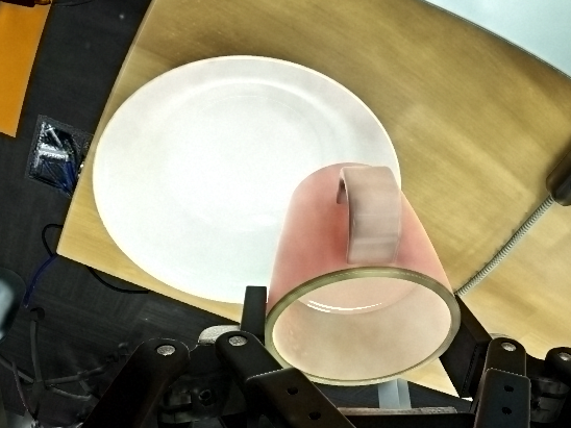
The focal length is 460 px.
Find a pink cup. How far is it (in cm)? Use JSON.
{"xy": [397, 311], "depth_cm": 17.7}
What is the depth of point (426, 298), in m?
0.16
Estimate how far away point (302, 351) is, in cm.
17.0
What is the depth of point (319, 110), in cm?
22.2
